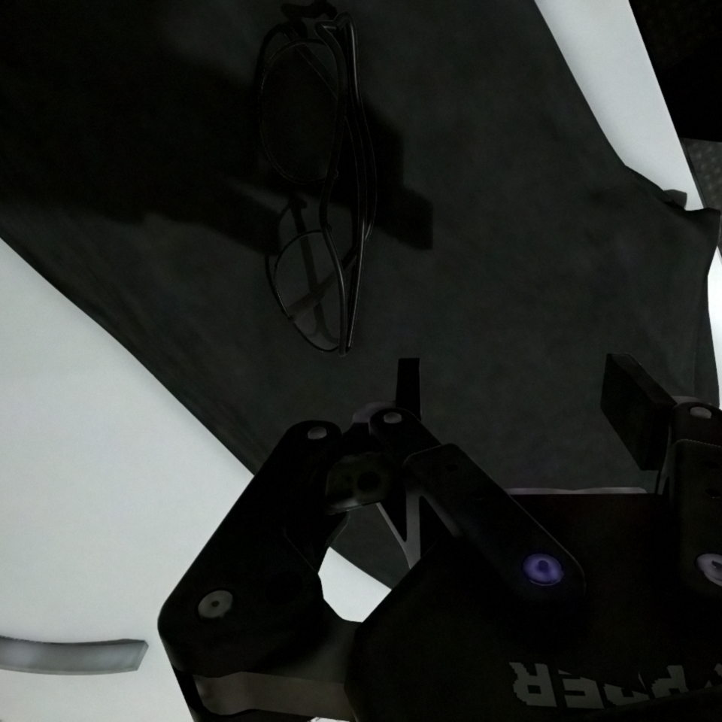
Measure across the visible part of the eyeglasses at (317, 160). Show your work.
Physical size ≈ 12.7 cm
Edges: (307, 38), (335, 350)
Size in the image = sqrt((335 - 307)^2 + (350 - 38)^2) = 313 px
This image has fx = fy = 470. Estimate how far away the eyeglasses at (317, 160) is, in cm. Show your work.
Distance from the camera = focal length * physical size / size in the image = 470 * 12.7 / 313 = 19.1 cm
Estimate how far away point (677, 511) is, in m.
0.081
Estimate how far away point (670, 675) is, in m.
0.062
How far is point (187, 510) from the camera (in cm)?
33.1
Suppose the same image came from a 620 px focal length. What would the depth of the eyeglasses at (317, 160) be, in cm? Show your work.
Distance from the camera = focal length * physical size / size in the image = 620 * 12.7 / 313 = 25.2 cm
